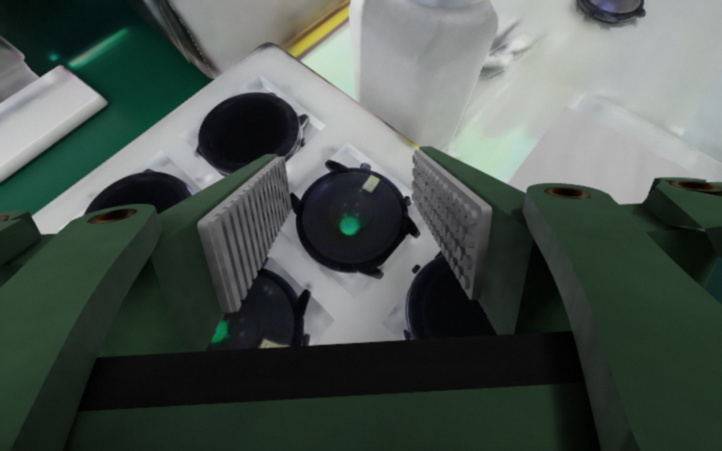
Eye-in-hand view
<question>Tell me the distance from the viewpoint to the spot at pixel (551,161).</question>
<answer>19.8 cm</answer>
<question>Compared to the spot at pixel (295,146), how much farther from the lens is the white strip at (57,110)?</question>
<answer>6.8 cm</answer>
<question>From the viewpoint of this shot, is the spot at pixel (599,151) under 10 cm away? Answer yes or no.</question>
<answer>no</answer>
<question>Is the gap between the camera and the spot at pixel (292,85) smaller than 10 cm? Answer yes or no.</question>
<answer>no</answer>
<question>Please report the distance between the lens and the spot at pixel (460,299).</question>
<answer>11.7 cm</answer>
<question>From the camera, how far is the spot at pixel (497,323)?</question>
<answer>5.8 cm</answer>
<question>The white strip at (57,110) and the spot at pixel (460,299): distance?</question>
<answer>29.4 cm</answer>
